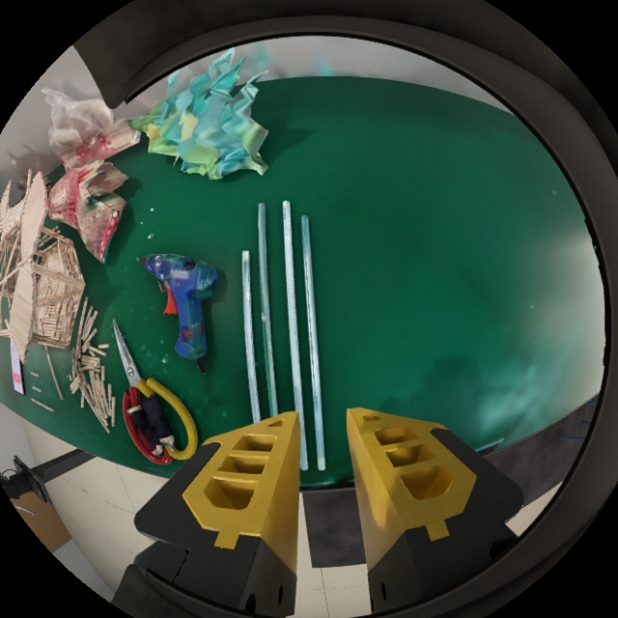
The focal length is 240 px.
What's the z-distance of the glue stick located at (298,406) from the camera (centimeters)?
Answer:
23.3cm
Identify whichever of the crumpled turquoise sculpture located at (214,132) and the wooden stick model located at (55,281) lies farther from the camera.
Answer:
The wooden stick model
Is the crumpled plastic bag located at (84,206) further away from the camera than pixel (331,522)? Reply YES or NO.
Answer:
NO
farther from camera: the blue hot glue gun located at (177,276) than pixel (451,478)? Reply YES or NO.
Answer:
YES
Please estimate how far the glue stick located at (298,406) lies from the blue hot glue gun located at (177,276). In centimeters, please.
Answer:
18.3cm
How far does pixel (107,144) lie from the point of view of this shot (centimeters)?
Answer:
24.6cm
